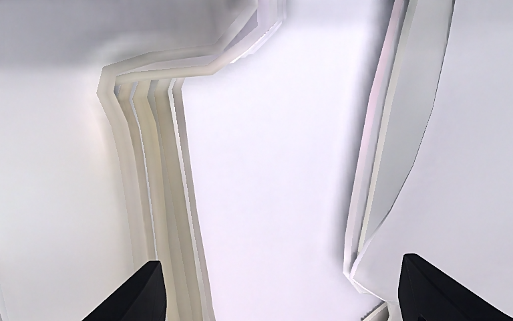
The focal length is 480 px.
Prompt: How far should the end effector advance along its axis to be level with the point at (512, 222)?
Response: 11.1 cm

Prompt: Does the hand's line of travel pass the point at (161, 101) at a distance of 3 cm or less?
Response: no

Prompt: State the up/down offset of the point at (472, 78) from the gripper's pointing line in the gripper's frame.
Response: up: 1.1 cm

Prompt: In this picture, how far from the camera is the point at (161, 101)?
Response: 23.4 cm

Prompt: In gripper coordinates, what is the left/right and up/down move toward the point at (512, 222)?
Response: right: 12.8 cm, down: 6.7 cm

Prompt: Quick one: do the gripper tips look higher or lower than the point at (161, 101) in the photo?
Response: lower

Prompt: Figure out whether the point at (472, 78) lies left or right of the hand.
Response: right

